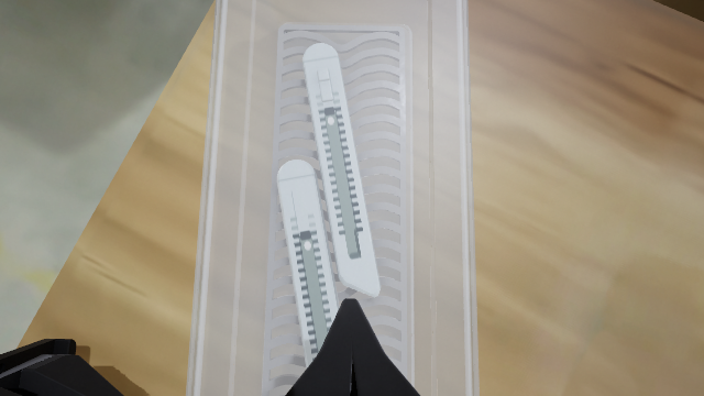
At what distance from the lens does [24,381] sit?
4.81 inches

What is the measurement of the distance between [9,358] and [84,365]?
3.7 centimetres

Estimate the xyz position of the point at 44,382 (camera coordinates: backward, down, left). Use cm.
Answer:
(-12.2, 7.5, 12.5)

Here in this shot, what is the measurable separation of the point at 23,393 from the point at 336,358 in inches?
5.81

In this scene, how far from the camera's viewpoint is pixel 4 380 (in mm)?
117

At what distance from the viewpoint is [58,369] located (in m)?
0.13

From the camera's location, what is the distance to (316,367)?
0.06 metres

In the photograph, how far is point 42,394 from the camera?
0.399ft

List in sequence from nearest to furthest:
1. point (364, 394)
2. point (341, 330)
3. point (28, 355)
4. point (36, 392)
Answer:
1. point (364, 394)
2. point (341, 330)
3. point (36, 392)
4. point (28, 355)

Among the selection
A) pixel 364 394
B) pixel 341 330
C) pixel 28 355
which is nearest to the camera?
pixel 364 394

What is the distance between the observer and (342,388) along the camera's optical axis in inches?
2.21

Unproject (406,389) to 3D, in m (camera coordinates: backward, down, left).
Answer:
(-0.056, 0.036, -0.010)

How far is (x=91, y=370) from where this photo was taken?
13.5 centimetres

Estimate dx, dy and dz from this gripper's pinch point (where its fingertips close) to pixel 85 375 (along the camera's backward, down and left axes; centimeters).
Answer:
(-2.6, 3.8, 11.5)

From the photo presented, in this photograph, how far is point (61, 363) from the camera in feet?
0.43

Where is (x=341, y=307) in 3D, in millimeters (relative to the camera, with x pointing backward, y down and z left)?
(-93, 34, 3)

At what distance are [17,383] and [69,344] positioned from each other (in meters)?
0.04

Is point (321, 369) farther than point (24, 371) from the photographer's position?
No

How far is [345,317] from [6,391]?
0.13 m

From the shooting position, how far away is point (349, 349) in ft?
0.23

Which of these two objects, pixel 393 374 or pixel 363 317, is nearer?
pixel 393 374

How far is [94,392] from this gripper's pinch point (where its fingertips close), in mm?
115

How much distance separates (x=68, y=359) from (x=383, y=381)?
159mm

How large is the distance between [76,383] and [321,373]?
5.24 inches

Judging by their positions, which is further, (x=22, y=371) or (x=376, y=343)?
(x=22, y=371)

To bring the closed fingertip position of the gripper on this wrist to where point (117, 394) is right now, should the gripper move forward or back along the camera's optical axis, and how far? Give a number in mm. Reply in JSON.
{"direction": "forward", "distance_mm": 24}
